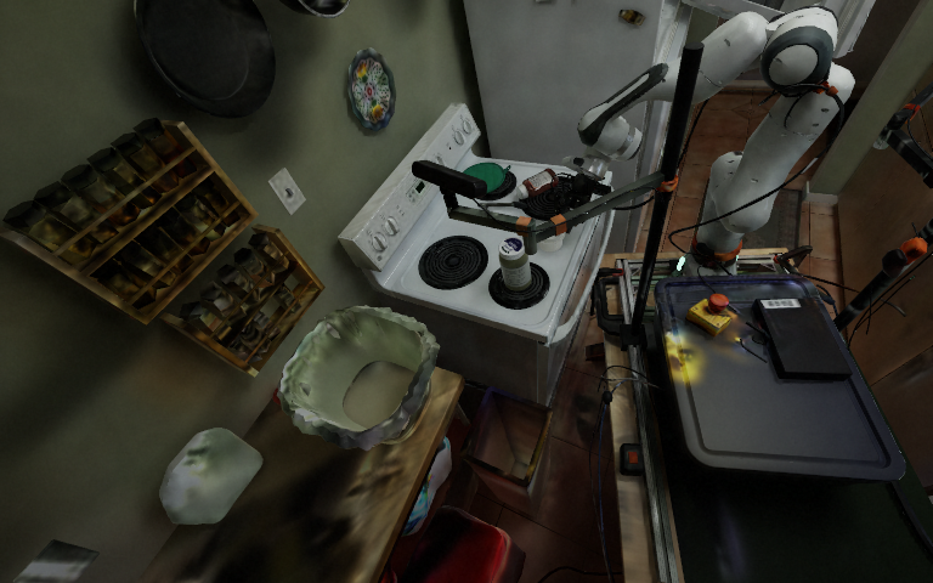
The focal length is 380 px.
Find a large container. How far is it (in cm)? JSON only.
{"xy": [328, 377], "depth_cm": 101.5}
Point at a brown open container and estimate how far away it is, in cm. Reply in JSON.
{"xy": [515, 469], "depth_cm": 169.1}
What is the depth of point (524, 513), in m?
1.590
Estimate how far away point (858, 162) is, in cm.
200.9
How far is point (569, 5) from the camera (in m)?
1.276
